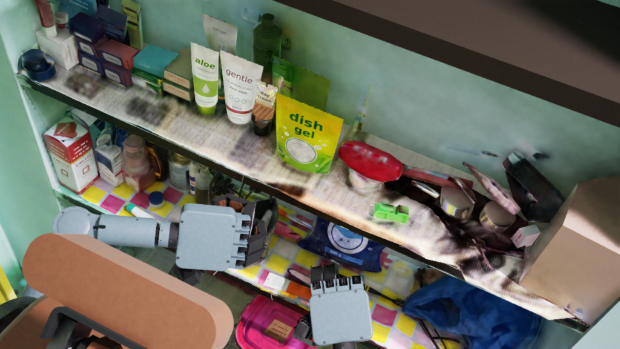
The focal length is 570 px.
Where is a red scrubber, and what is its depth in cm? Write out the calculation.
Position in the image: (366, 159)
Opposite edges: (339, 148), (400, 175)
Span in pixels = √((400 − 339)² + (175 − 148)²) = 67 px
Actual span ≈ 10.9 cm
Depth = focal length × actual span / span in pixels = 570 × 10.9 / 67 = 92.7 cm
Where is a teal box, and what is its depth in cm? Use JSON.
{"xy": [161, 57], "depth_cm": 103.5}
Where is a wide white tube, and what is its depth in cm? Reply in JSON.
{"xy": [246, 82], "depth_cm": 95.9}
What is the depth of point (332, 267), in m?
1.097
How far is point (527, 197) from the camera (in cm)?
91.7
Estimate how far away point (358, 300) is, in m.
1.035
